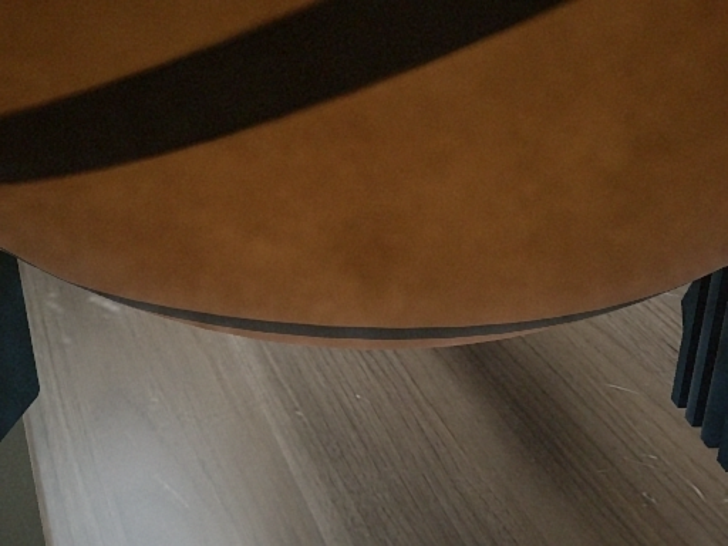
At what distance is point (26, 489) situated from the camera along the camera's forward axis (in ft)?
4.207

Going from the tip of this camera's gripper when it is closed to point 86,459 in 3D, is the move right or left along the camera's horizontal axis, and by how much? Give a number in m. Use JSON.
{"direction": "left", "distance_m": 0.133}

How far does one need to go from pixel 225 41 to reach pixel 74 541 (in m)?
0.341

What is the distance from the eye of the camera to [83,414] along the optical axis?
0.369 metres

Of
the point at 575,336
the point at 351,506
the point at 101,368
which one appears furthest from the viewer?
the point at 575,336

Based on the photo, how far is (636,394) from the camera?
1.273 ft

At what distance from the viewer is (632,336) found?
420 millimetres

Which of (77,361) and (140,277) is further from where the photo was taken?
(77,361)

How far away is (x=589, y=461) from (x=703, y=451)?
0.194 ft

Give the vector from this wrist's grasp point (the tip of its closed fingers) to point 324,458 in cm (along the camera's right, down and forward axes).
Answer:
(-1.8, 8.6, 27.0)

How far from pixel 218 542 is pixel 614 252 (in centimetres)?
31.5

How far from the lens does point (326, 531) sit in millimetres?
325

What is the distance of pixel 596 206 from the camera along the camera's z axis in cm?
3.5

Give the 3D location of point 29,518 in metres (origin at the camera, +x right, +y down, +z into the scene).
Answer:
(-0.574, 0.420, 1.242)

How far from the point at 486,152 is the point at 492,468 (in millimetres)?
341

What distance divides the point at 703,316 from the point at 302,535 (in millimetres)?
277

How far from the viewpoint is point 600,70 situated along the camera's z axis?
28mm

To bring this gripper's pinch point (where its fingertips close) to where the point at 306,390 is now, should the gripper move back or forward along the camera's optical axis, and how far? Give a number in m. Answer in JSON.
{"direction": "forward", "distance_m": 0.301}

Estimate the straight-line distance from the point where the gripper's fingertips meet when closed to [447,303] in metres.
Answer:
0.041

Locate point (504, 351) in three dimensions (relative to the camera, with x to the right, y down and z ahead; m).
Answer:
(0.079, 0.044, 0.408)

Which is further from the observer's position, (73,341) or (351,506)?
(73,341)

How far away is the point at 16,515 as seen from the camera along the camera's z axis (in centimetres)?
124.6

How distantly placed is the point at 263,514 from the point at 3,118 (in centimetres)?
32.2

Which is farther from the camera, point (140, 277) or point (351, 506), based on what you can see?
point (351, 506)

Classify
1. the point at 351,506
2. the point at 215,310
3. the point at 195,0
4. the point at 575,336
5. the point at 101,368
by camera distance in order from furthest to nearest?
the point at 575,336
the point at 101,368
the point at 351,506
the point at 215,310
the point at 195,0

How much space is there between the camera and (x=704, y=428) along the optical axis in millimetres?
77

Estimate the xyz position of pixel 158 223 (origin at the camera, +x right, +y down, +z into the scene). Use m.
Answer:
(-0.010, -0.002, 0.036)
